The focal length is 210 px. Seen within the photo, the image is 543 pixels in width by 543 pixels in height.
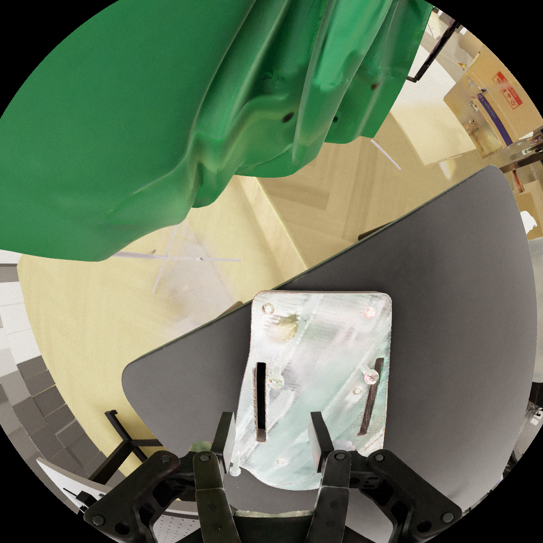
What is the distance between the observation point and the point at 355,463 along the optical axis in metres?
0.067

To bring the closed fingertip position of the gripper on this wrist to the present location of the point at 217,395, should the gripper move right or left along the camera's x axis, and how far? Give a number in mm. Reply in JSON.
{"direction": "left", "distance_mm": 58}

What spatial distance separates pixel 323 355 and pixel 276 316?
5.4cm

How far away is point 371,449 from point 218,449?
0.215 metres

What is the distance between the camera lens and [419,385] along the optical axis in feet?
0.631

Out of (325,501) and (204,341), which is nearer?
(325,501)

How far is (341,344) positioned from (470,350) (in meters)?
0.214

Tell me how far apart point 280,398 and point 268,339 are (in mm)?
62

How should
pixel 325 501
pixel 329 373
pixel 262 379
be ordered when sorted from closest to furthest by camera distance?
pixel 325 501 → pixel 329 373 → pixel 262 379

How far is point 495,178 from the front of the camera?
0.182 metres

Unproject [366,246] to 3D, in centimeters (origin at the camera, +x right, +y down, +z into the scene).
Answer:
(9.1, -2.4, 19.3)

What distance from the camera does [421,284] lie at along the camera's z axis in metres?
0.191

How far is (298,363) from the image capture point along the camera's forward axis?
175mm

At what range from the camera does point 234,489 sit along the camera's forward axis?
0.204 meters

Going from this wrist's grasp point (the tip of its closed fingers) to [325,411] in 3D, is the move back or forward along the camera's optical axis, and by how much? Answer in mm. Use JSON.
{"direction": "forward", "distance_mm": 59}

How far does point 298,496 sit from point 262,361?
27.9cm

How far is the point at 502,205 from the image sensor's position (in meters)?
0.182

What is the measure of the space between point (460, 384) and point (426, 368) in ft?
0.308

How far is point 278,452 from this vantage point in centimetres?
17.8

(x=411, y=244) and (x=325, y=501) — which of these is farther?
(x=411, y=244)

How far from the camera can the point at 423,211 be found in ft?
0.621

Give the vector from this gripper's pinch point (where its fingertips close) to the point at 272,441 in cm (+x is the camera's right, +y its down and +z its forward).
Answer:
(0.1, 8.2, 6.1)

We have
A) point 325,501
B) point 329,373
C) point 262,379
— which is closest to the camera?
point 325,501

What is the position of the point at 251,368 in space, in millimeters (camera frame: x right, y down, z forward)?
(-18, 86, 177)

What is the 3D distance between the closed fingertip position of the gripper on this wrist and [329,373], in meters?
0.078

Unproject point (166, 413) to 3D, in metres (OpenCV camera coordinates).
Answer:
(-0.131, 0.176, 0.203)

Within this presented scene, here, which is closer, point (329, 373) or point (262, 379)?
point (329, 373)
